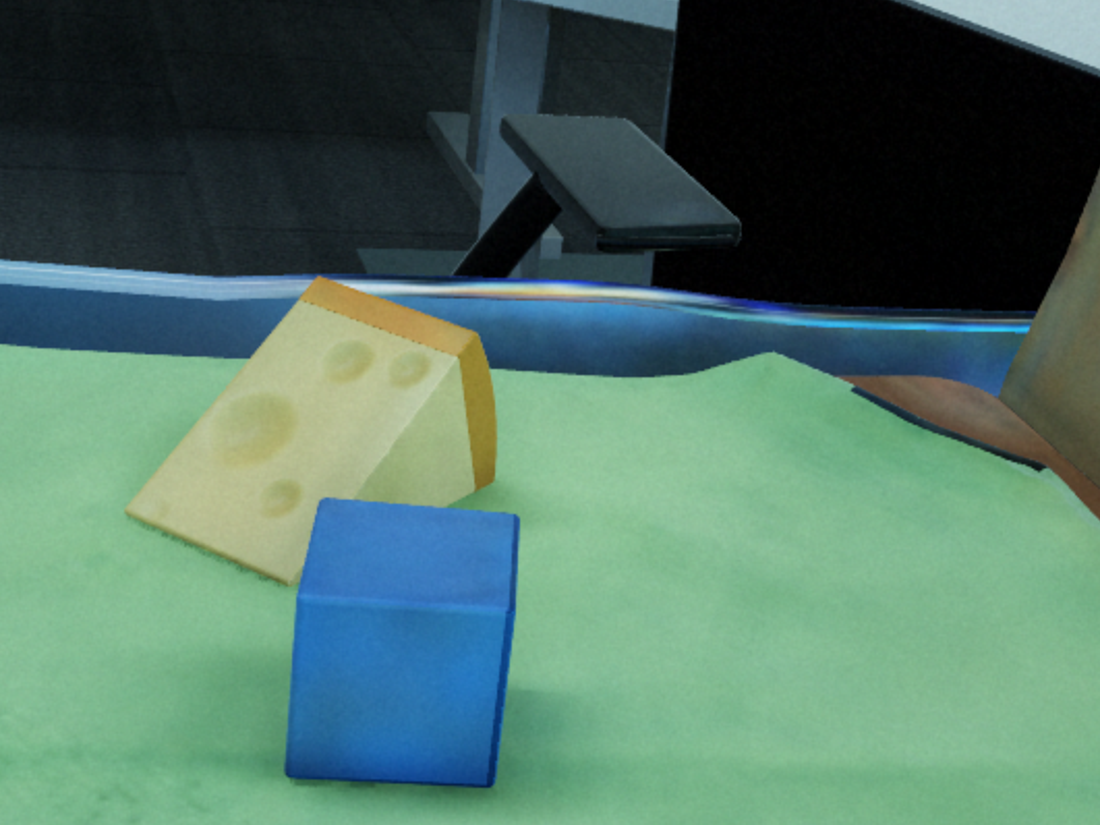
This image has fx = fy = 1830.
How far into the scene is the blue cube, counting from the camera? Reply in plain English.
24.4 cm from the camera.
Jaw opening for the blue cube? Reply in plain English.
Around 2.8 cm across.
